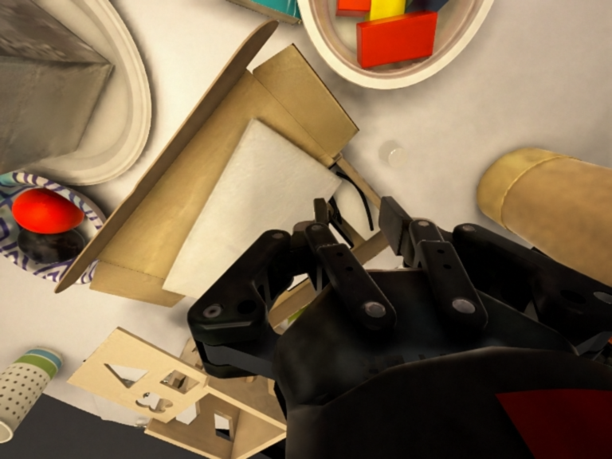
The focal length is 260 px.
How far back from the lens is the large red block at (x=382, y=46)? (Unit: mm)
218

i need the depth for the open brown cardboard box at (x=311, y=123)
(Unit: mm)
237

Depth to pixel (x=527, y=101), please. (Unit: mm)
288

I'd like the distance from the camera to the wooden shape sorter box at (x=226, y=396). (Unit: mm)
301

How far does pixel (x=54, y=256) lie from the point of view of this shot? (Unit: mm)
320

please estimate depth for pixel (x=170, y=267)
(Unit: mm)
312

